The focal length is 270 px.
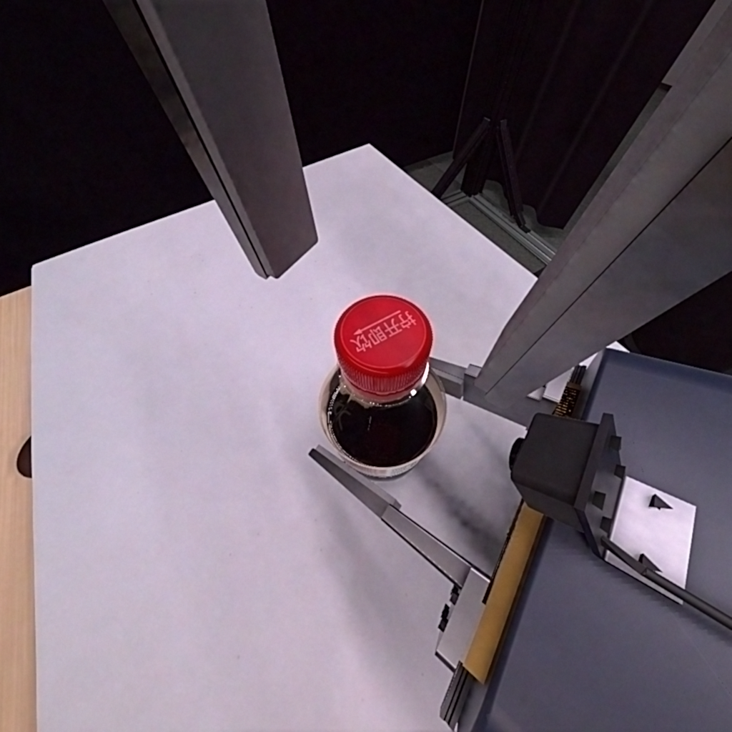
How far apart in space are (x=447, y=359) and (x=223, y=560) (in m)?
0.235

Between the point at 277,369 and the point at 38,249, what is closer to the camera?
the point at 277,369

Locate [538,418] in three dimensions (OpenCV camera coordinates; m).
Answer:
(0.052, 0.016, 0.082)

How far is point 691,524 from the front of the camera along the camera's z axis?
7.8 centimetres

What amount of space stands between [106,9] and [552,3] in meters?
1.360

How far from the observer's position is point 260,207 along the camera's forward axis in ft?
0.181

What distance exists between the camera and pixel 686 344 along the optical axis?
0.460 meters

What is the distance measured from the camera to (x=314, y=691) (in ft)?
0.522

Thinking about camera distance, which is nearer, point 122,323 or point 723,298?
point 122,323

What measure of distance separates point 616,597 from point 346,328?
0.350 feet

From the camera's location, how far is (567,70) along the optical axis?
935 millimetres

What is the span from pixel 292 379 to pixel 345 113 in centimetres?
143.6

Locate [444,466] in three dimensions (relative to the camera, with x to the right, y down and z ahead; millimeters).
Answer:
(62, 79, 212)

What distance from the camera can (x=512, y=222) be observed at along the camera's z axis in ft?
4.322

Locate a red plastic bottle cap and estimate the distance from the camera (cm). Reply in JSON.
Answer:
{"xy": [378, 328], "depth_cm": 7.9}

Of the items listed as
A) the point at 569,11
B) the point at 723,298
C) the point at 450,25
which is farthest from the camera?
the point at 450,25

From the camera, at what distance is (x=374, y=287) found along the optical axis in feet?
0.986

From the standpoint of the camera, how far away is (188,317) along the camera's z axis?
292 millimetres
